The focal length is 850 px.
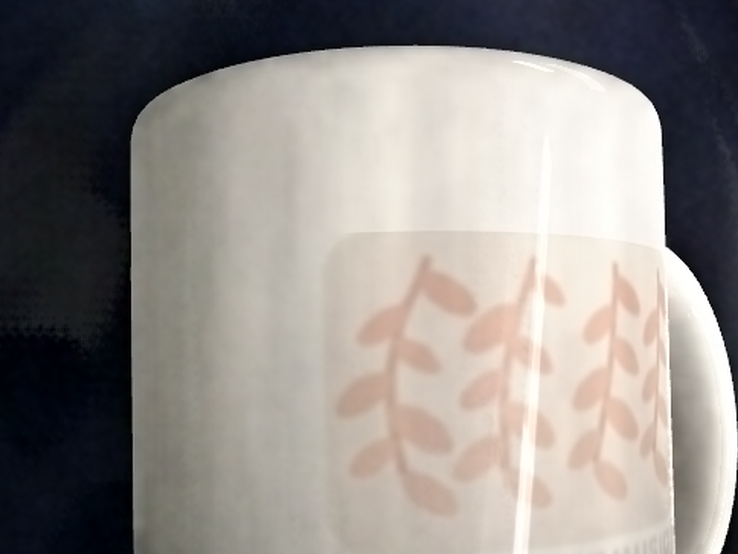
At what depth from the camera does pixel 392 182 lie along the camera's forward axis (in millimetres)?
96

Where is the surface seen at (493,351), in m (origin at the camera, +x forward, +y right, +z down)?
(0.095, 0.014, 0.008)

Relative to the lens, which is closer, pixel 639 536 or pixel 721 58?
pixel 639 536

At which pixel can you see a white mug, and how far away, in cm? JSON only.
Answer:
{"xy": [407, 235], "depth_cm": 9.5}

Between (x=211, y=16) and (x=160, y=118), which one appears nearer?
(x=160, y=118)

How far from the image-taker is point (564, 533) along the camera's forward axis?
0.095 m

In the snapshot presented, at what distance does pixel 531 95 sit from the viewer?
0.099 meters

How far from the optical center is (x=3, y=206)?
0.563 ft

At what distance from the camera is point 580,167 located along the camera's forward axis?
0.333 ft

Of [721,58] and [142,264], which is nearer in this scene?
[142,264]

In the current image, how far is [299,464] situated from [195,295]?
0.97 inches

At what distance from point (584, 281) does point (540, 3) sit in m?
0.107

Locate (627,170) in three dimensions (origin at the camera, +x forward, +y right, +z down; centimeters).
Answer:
(10.7, 3.3, -1.4)

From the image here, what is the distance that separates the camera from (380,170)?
0.096 metres

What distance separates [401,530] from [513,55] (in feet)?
0.183

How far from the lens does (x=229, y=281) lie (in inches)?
3.95

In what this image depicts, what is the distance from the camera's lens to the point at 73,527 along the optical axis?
16.6 cm
